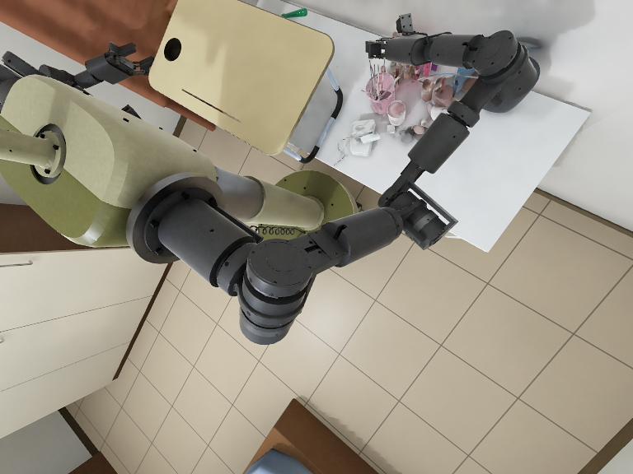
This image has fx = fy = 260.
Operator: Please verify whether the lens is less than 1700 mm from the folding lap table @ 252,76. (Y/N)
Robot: Y
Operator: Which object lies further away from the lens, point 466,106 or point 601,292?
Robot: point 601,292
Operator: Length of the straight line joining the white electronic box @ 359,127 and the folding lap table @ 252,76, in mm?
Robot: around 366 mm
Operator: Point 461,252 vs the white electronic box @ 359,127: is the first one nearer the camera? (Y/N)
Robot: N
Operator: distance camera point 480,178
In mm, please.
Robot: around 790 mm
